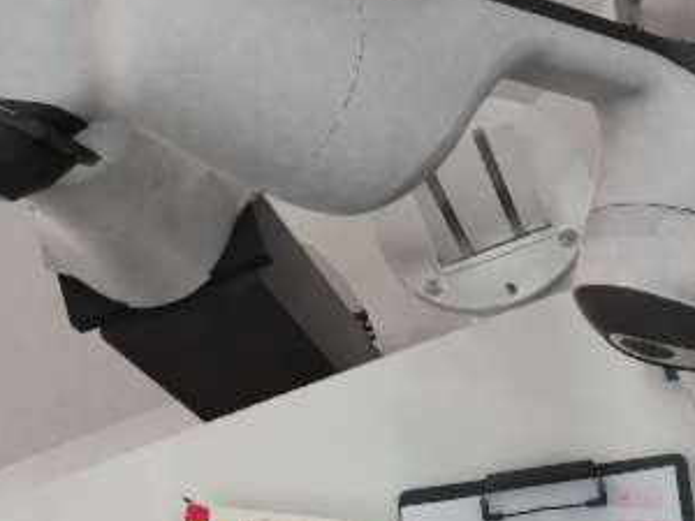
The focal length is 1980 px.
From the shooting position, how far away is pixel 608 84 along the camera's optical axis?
1.084 meters

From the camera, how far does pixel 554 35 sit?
1.046 m

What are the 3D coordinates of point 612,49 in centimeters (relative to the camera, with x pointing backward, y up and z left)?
(-107.0, 11.4, -14.3)

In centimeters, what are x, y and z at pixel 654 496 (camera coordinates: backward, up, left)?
(-147.5, -17.7, -23.1)

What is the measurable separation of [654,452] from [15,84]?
0.715 m

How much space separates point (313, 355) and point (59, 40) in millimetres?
900

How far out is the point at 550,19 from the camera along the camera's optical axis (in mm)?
1047

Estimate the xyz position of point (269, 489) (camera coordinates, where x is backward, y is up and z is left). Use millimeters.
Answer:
(-1548, -180, 61)

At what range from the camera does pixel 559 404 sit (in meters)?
1.519

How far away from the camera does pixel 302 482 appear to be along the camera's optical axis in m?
1.544

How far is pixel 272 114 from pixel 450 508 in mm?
646

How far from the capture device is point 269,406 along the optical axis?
1.569m

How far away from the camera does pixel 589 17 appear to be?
1.064m

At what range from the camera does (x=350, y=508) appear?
1529 mm

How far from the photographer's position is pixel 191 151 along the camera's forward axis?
3.111 ft
